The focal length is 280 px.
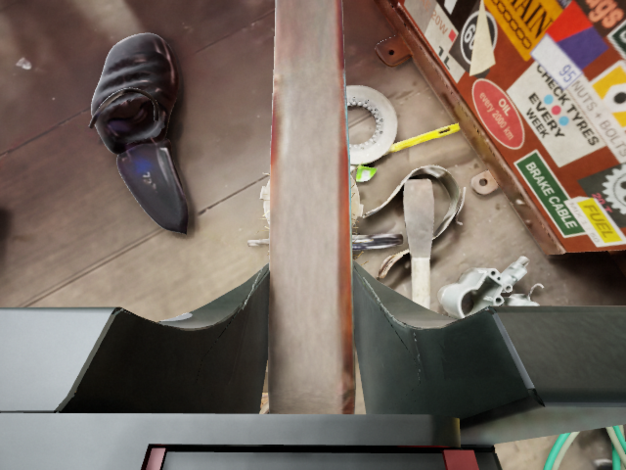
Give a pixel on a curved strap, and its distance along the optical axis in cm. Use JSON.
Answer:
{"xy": [441, 175], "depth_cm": 34.7}

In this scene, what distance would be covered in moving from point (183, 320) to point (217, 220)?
304 millimetres

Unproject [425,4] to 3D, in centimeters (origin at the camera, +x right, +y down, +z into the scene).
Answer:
(12.4, -25.4, 31.3)

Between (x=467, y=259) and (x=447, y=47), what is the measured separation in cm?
24.5

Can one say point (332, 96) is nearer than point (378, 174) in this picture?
Yes

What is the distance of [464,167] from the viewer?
360mm

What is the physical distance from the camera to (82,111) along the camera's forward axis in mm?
378

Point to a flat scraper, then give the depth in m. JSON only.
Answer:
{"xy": [421, 272], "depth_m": 0.328}

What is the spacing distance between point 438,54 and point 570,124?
0.543ft

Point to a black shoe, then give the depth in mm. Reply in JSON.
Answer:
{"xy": [141, 110], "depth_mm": 346}

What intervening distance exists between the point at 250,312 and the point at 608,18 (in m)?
0.289

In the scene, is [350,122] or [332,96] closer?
[332,96]

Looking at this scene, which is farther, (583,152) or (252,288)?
(583,152)

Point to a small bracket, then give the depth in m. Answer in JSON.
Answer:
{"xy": [474, 185], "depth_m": 0.353}

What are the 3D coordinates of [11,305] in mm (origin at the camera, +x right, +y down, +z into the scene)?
(-376, 87, 354)

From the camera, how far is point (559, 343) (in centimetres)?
3.0

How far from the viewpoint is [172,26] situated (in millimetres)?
388

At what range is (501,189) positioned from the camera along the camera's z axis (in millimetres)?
356

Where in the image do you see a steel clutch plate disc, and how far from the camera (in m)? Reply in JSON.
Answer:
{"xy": [359, 94], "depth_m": 0.366}

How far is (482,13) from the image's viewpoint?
10.28 inches

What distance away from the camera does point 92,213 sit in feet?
1.194

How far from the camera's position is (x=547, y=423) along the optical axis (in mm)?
37
